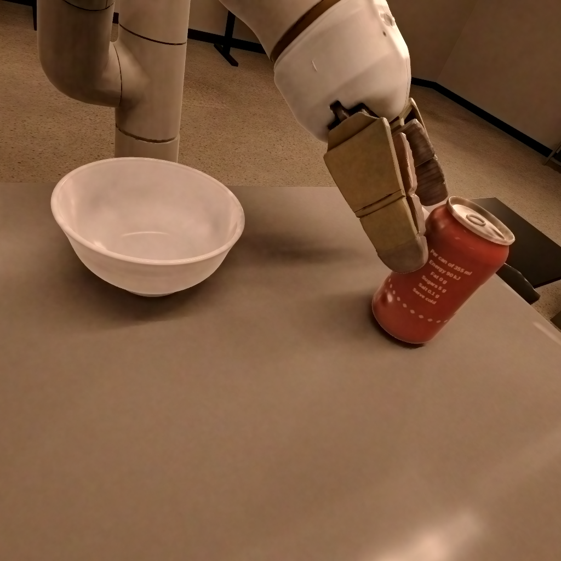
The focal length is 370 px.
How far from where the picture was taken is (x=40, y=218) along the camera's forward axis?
0.319m

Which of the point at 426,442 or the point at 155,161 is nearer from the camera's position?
the point at 426,442

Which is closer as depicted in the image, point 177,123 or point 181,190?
point 181,190

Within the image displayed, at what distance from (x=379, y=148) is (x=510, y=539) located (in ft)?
0.839

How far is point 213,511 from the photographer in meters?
0.198

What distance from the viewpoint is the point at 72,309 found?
26.3cm

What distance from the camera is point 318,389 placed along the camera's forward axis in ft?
0.891

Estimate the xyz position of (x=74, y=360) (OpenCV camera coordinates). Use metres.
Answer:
(-0.132, 0.051, 0.237)

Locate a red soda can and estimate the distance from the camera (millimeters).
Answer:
[459,259], 261 millimeters

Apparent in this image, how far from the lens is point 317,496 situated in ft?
0.714

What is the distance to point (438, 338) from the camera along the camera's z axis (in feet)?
1.145

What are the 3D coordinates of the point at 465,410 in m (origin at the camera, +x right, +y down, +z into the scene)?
(0.149, 0.104, 0.295)

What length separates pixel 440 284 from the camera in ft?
0.907

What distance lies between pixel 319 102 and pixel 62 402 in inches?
9.44

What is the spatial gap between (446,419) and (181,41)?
33.94 inches

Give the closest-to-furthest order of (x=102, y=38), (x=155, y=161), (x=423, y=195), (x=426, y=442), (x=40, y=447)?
(x=40, y=447) → (x=426, y=442) → (x=155, y=161) → (x=423, y=195) → (x=102, y=38)

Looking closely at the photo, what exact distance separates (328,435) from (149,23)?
2.729ft

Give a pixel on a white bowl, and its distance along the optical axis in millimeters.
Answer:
(161, 241), 321 millimeters

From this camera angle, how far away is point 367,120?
0.225m
